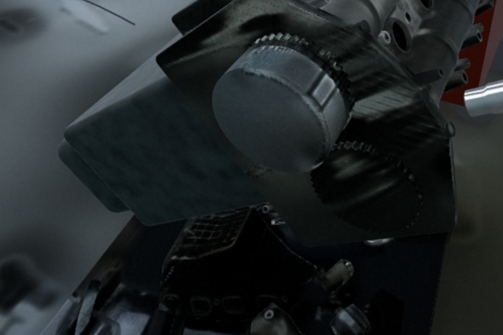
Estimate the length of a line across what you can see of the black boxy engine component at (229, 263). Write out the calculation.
Physical span: about 29.5 cm
Edges: (166, 257), (315, 272)
Span in the image = sqrt((315 - 166)^2 + (272 - 257)^2) = 150 px
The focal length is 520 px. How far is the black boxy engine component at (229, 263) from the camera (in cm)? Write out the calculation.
Distance = focal length * physical span / span in the image = 520 * 29.5 / 150 = 102.3 cm
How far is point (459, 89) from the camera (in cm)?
140.6
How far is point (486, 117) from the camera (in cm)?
154.1
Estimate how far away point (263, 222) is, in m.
1.081
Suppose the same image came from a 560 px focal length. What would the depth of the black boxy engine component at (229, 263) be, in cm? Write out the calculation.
Distance = focal length * physical span / span in the image = 560 * 29.5 / 150 = 110.1 cm
